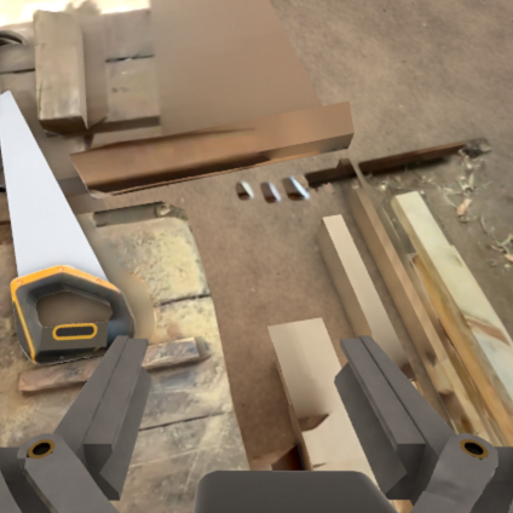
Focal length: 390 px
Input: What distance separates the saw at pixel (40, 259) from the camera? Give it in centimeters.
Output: 53.8 cm
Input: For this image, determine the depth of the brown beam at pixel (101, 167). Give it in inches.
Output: 24.3 in
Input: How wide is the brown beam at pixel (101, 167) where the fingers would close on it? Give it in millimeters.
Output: 81 mm
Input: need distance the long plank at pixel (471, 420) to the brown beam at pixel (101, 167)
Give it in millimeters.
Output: 1329 mm
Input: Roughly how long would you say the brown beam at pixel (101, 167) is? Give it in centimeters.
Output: 45.2 cm
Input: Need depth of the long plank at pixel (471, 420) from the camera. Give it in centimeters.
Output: 126.7 cm
